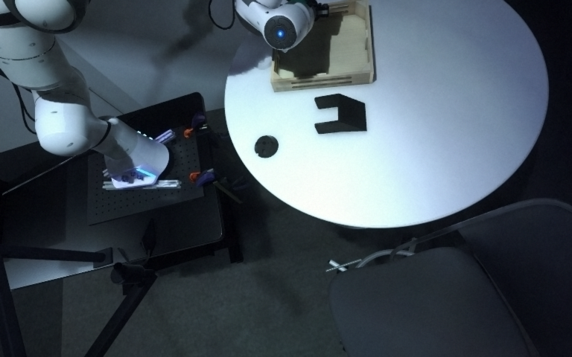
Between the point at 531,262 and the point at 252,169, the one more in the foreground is the point at 531,262.
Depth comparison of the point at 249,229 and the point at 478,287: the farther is the point at 249,229.
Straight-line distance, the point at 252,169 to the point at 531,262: 69.1 cm.
